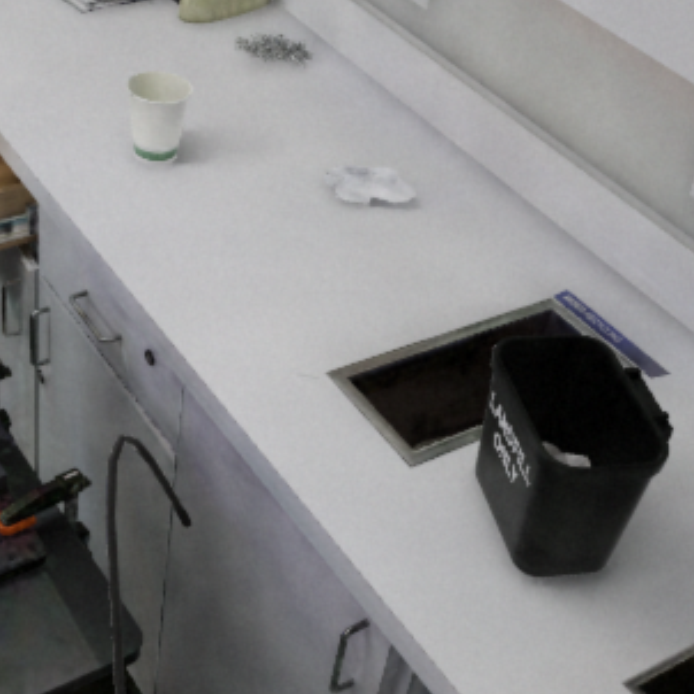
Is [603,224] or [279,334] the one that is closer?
[279,334]

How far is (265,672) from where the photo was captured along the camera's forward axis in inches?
62.70

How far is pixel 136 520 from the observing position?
181.8cm

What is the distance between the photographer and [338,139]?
1890 millimetres

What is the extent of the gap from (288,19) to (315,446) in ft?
3.334

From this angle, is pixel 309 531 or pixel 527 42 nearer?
pixel 309 531

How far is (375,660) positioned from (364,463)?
0.663 feet

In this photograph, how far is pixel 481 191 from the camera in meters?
1.834

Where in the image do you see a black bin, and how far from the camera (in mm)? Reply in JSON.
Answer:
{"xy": [568, 506], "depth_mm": 1223}

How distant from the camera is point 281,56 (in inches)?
80.17

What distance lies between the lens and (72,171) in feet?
5.669

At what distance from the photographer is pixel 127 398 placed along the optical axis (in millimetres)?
1721

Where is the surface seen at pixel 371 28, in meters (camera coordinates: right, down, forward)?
(0.038, -0.497, 2.013)

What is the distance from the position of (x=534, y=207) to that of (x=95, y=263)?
2.029 ft

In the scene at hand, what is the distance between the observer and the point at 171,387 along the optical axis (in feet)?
5.225

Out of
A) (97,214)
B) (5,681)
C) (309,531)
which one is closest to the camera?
(5,681)

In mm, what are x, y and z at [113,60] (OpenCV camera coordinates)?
(-361, -443, 1975)

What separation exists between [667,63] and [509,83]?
2.184ft
